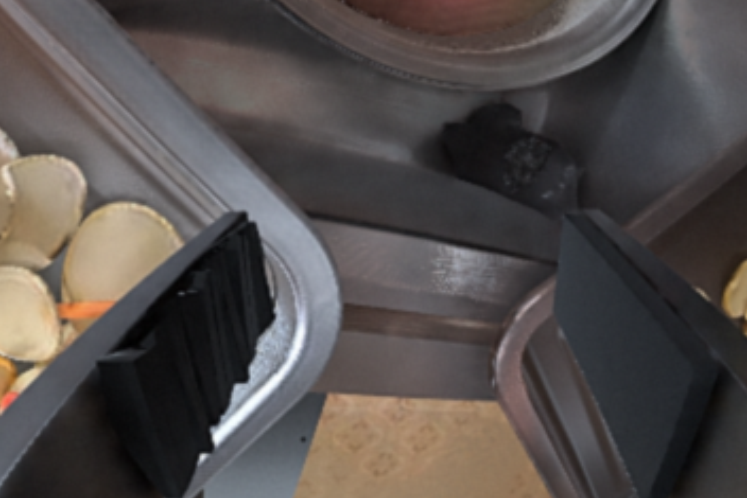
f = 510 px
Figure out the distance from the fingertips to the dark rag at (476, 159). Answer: about 0.368 metres
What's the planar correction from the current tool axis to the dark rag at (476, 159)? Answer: right by 0.054 metres, down by 0.048 metres
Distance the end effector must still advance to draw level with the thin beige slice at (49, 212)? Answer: about 0.046 metres
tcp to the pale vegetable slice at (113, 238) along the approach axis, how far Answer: about 0.055 metres
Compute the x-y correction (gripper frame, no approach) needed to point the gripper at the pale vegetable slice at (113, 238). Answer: left by 0.096 metres, down by 0.012 metres
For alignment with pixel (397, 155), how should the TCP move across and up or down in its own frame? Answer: left by 0.015 metres, down by 0.045 metres
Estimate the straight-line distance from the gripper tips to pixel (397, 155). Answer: about 0.367 metres
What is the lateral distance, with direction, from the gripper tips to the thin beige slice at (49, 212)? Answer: left by 0.113 metres
